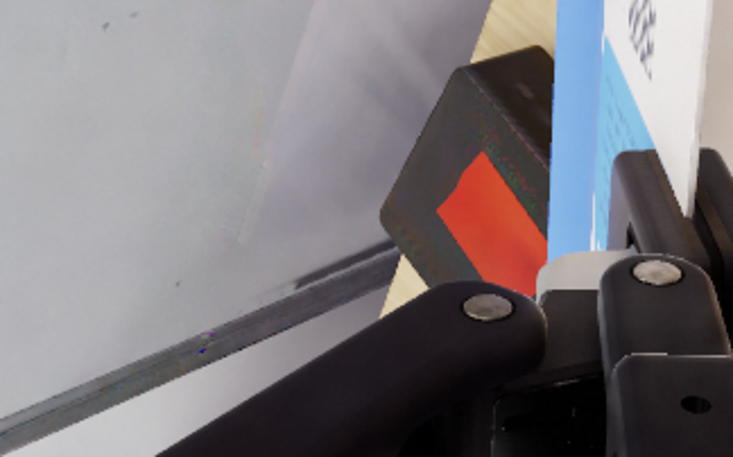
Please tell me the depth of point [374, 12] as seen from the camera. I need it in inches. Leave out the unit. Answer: 47.7
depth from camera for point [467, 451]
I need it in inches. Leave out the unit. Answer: 4.7
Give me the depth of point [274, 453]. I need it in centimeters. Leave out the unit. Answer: 9.9
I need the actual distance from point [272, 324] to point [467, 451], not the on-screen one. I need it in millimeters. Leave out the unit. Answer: 1276
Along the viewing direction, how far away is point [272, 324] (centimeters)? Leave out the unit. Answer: 138.7
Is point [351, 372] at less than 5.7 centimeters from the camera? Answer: No.
